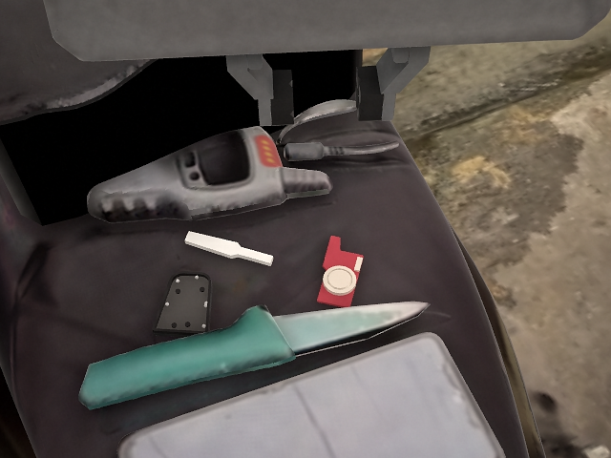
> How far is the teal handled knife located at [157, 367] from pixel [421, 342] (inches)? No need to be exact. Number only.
5
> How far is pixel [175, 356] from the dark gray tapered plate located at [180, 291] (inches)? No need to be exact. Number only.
2
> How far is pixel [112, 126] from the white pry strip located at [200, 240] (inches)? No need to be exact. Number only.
3
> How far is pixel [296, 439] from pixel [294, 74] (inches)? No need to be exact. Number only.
9
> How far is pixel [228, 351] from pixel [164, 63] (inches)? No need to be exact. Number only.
6
